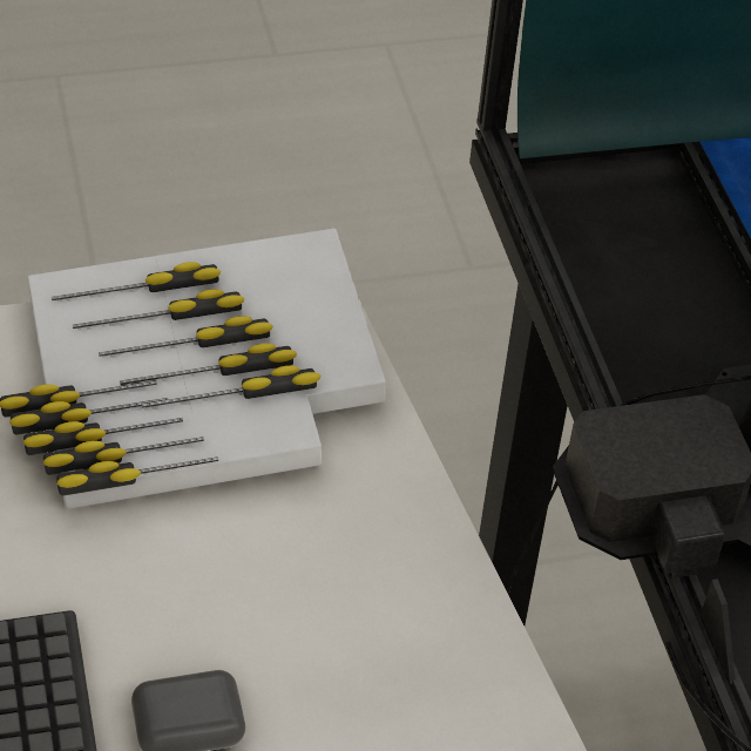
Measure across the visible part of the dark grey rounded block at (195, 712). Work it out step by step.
Real size ≈ 6.9 cm
Edges: (134, 722), (241, 705)
Apparent size = √((241 - 134)² + (722 - 705)²) = 108 px
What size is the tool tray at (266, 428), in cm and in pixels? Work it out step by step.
Real size ≈ 25.8 cm
Edges: (31, 395), (370, 336)
Apparent size = √((370 - 31)² + (395 - 336)²) = 344 px
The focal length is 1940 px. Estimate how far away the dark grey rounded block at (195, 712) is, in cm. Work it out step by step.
Distance from the camera = focal length · real size / apparent size = 1940 · 6.9 / 108 = 123.9 cm
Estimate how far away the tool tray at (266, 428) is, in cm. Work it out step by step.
Distance from the camera = focal length · real size / apparent size = 1940 · 25.8 / 344 = 145.5 cm
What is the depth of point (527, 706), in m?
1.295
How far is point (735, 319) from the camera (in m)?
1.534
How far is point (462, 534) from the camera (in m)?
1.393
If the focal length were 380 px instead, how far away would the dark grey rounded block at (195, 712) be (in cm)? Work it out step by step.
Distance from the camera = focal length · real size / apparent size = 380 · 6.9 / 108 = 24.3 cm
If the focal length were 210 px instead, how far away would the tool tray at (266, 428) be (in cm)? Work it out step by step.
Distance from the camera = focal length · real size / apparent size = 210 · 25.8 / 344 = 15.8 cm
